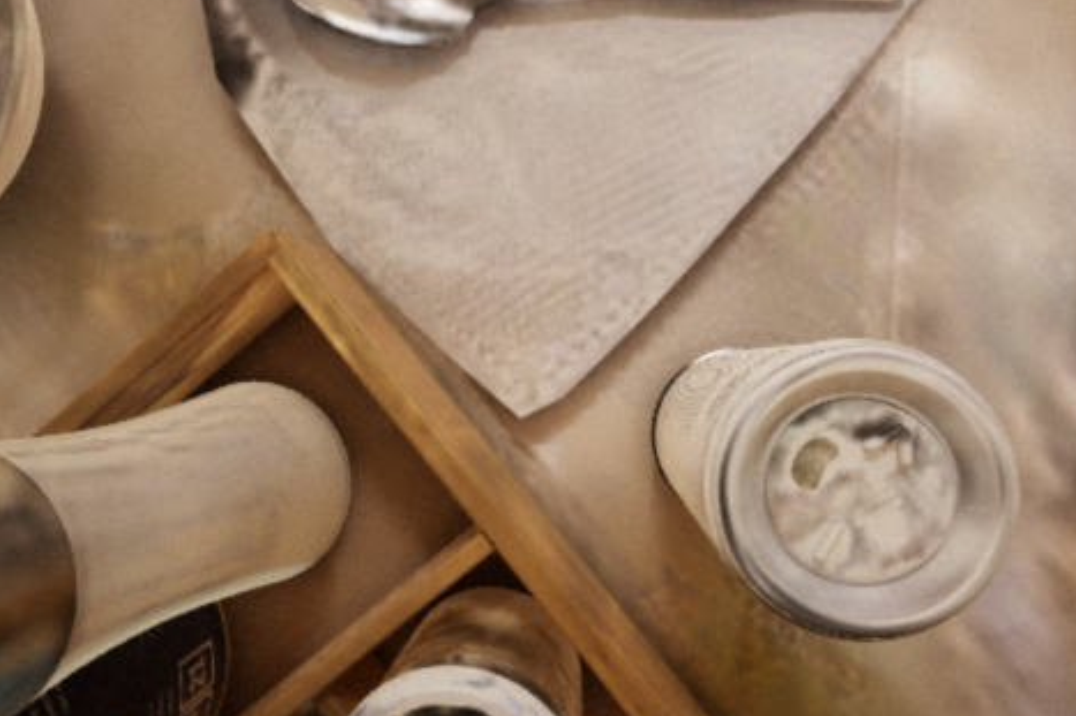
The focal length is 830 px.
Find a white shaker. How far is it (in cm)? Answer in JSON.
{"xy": [793, 480], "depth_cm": 14.3}
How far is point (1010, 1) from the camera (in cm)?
24.3
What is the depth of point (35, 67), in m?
0.240
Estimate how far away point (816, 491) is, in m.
0.142
